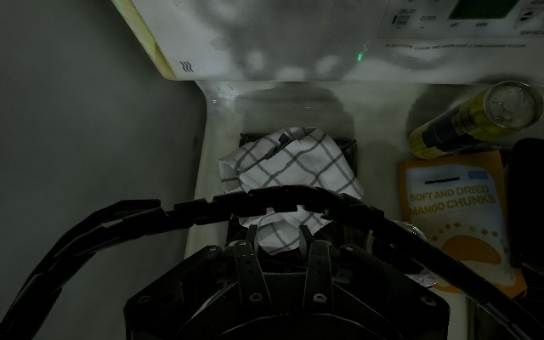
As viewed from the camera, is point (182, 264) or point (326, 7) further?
point (326, 7)

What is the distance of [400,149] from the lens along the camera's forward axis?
1.154 feet

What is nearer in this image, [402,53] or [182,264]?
[182,264]

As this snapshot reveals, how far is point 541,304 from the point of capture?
0.995 feet

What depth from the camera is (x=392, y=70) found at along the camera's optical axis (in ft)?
0.722

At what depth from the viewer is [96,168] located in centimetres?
21.6

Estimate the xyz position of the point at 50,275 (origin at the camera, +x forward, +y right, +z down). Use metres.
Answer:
(0.057, -0.064, 0.031)

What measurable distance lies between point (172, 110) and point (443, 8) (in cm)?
35.8

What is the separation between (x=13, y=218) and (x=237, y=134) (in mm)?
294

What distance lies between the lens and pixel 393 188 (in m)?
0.342

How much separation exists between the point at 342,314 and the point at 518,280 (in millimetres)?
337

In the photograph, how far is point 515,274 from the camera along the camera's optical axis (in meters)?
0.248

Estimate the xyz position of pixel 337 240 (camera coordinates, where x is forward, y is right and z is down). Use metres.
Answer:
(0.354, 0.117, 0.128)

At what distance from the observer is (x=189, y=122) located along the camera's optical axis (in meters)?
0.390

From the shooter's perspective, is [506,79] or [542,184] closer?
[506,79]

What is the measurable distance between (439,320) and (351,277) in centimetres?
4.9

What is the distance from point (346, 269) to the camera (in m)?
0.125
